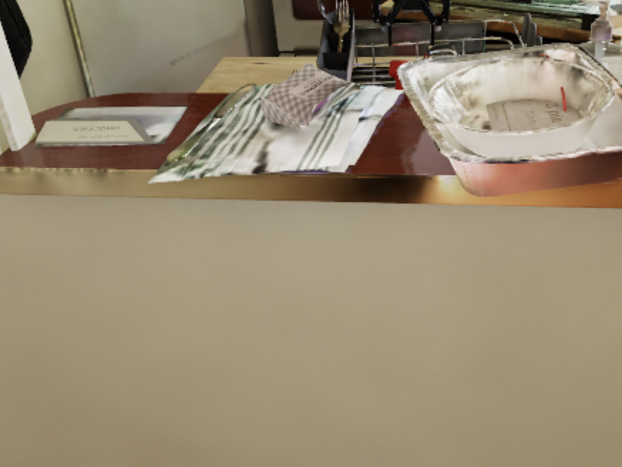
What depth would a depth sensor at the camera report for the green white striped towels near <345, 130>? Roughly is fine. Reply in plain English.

I'd say 105 centimeters.

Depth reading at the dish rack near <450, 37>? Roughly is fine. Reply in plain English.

Roughly 153 centimeters from the viewpoint.

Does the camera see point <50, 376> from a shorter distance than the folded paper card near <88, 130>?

no

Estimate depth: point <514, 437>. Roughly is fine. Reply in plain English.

Roughly 123 centimeters.

